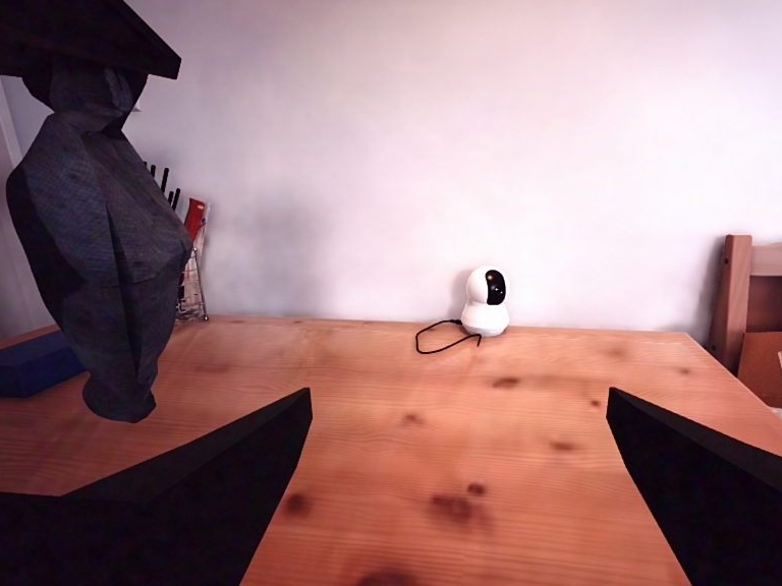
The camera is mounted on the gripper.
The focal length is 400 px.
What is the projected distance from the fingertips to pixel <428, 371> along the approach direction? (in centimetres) 40.4 cm
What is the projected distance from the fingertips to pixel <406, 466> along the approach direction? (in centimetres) 21.0 cm
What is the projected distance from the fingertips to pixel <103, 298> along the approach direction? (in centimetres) 6.6 cm
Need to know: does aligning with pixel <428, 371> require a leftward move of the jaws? yes
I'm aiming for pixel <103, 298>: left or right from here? left
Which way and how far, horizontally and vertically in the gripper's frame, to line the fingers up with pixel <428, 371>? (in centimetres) left by 2.8 cm / down by 18.6 cm
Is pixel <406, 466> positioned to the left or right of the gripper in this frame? left
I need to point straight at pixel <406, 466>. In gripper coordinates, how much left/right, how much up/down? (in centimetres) left by 4.0 cm / down by 18.8 cm
